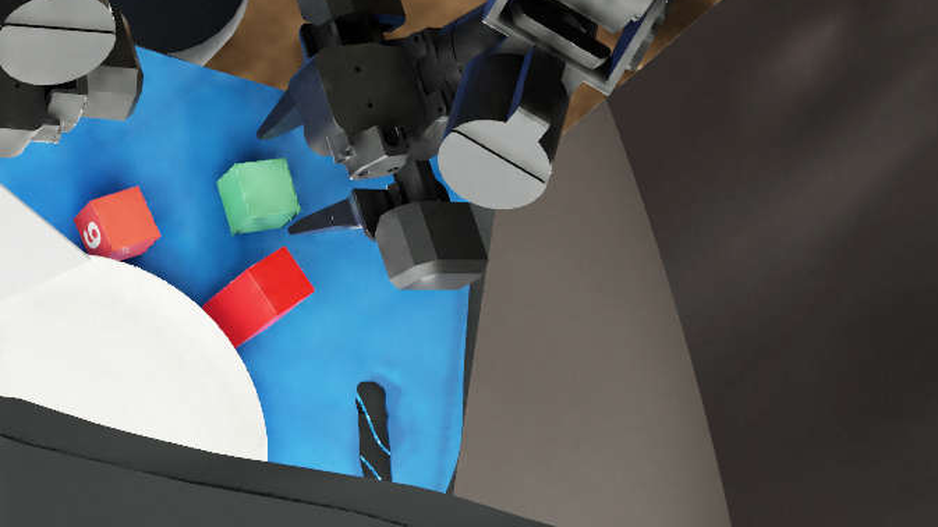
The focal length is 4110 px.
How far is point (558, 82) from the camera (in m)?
2.058
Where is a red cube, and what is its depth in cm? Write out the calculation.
Position in the image: (126, 216)
Endpoints: (83, 241), (150, 212)
Size in pixels = sqrt((150 - 83)^2 + (241 - 212)^2) = 73 px
Physical size: about 3.9 cm
Distance = focal length * physical size / size in pixels = 4110 * 3.9 / 73 = 219.6 cm
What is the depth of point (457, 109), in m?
2.056
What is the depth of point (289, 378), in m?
2.219
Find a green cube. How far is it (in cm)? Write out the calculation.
Position in the image: (257, 208)
Endpoints: (224, 206), (293, 186)
Size in pixels = sqrt((293 - 224)^2 + (206 - 186)^2) = 72 px
Physical size: about 3.9 cm
Distance = focal length * physical size / size in pixels = 4110 * 3.9 / 72 = 222.6 cm
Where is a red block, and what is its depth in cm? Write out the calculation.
Position in the image: (252, 307)
Endpoints: (241, 273), (276, 320)
Size in pixels = sqrt((276 - 241)^2 + (320 - 273)^2) = 59 px
Physical size: about 3.1 cm
Distance = focal length * physical size / size in pixels = 4110 * 3.1 / 59 = 215.9 cm
